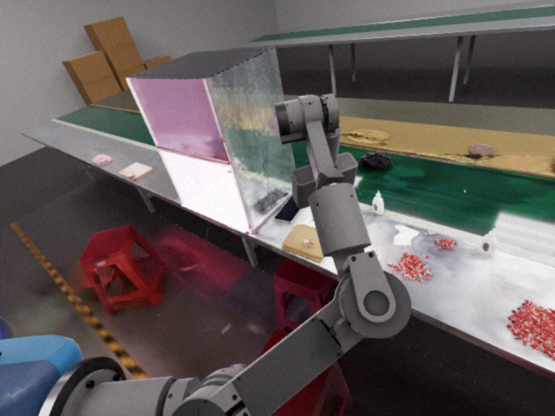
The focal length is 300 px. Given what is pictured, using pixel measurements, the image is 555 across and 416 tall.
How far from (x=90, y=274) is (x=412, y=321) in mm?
1841

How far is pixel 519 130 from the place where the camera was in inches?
52.80

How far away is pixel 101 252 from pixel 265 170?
1264mm

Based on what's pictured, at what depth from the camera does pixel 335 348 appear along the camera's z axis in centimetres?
33.3

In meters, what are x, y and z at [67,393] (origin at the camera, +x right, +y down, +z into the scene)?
(-0.283, 0.250, 0.406)

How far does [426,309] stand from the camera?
0.772m

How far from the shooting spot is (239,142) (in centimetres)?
97.0

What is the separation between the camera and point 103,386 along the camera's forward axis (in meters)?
0.440

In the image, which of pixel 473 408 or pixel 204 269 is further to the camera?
pixel 204 269

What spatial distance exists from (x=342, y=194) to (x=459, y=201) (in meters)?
0.845

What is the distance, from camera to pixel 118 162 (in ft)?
6.419

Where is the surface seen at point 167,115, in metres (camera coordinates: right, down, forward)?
(-0.379, -0.319, 1.043)

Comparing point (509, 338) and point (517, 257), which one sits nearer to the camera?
point (509, 338)

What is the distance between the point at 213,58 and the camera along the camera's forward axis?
1.025 metres

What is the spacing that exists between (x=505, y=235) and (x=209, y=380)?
94.4cm

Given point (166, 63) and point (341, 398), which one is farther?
point (341, 398)

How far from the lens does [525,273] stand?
2.617ft
